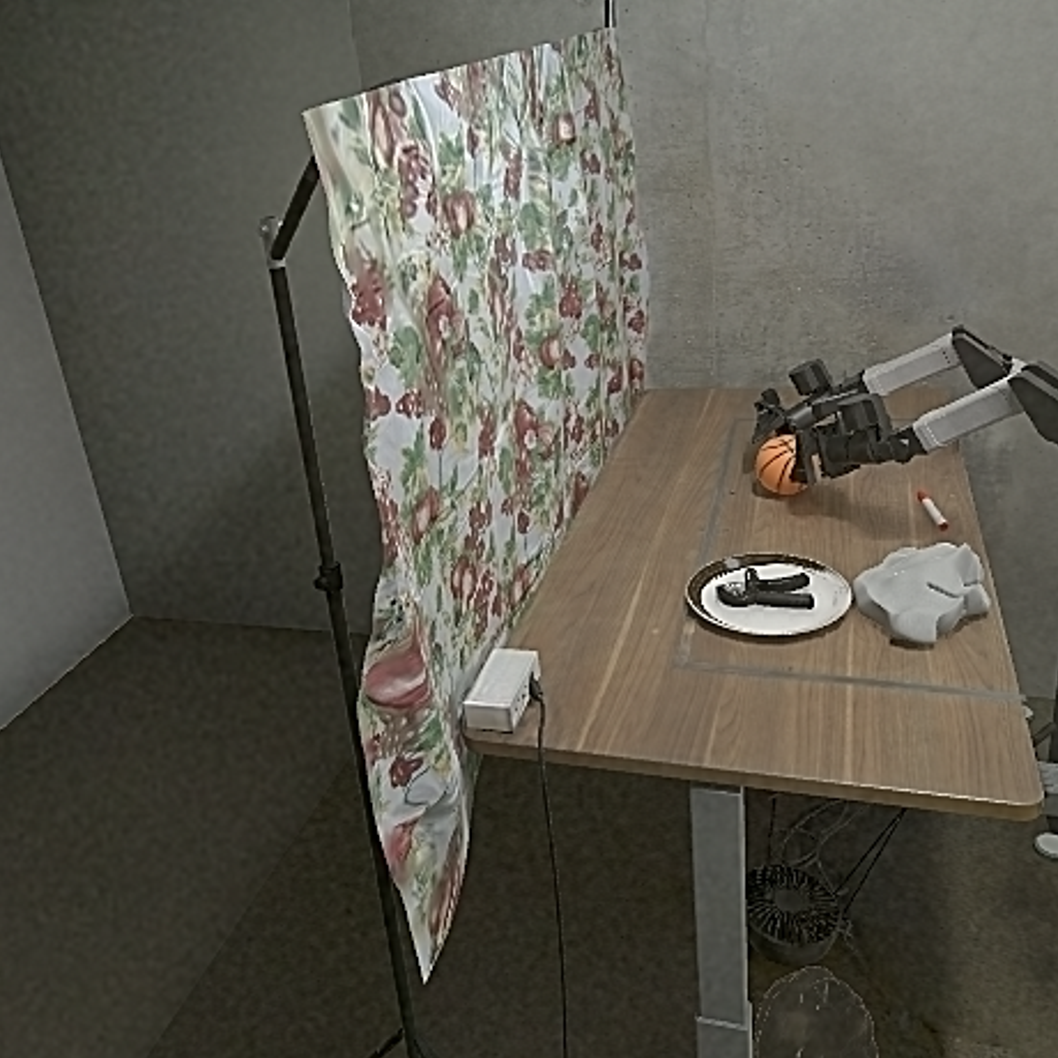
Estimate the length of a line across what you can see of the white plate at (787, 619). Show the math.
Real size ≈ 26.2 cm
Edge pixels: (685, 593), (851, 593)
Apparent size = 851 − 685 = 166 px
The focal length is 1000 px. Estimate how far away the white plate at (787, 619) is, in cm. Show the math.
Depth = focal length × real size / apparent size = 1000 × 26.2 / 166 = 157.8 cm
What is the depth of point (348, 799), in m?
2.605
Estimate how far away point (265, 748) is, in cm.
284.0
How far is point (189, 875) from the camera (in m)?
2.418
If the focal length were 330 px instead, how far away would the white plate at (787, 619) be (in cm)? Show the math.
Depth = focal length × real size / apparent size = 330 × 26.2 / 166 = 52.1 cm
